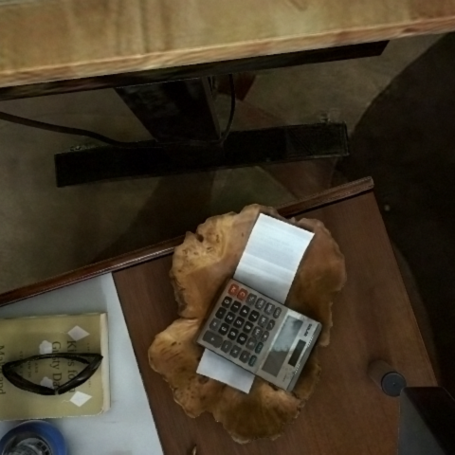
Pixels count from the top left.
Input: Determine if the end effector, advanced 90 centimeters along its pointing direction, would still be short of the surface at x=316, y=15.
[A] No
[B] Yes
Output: [A]
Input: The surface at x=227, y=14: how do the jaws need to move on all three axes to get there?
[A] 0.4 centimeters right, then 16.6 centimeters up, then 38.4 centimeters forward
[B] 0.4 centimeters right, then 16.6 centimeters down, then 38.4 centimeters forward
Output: [A]
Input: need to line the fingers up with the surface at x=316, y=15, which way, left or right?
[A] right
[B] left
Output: [A]
